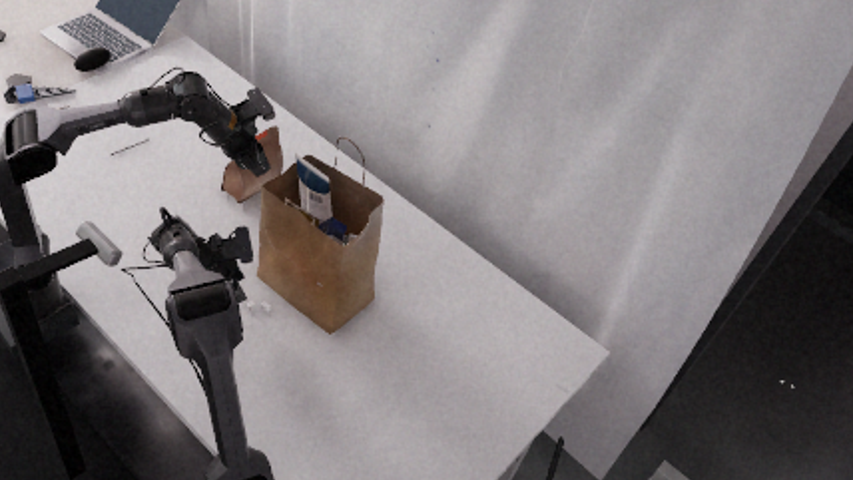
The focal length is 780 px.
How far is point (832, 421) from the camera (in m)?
2.353
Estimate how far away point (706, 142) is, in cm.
128.6
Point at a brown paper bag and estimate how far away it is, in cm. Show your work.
Pixel: (307, 257)
Opposite edges: (259, 239), (378, 250)
Size in the image = √((378 − 259)² + (250 − 239)²) = 120 px
Real size ≈ 23.4 cm
Depth = focal length × real size ÷ size in the image = 780 × 23.4 ÷ 120 = 152.1 cm
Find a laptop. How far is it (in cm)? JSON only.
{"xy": [130, 4], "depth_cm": 214.8}
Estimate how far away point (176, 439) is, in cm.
138.7
